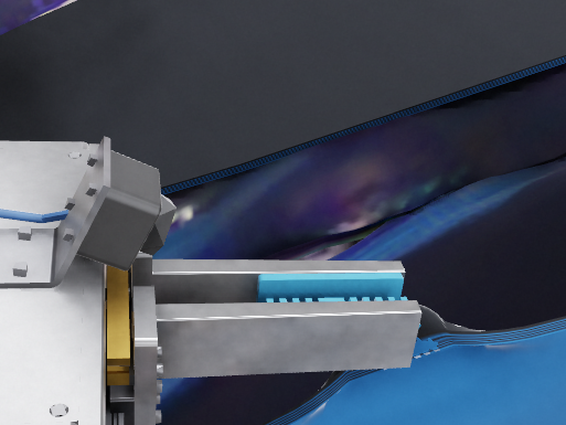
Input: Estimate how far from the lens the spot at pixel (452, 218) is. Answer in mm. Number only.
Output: 629
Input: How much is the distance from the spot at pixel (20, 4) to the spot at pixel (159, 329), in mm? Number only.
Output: 574
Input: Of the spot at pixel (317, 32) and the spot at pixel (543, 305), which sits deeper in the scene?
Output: spot at pixel (317, 32)
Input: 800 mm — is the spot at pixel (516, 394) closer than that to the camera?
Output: Yes
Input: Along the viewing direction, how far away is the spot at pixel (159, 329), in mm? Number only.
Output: 281
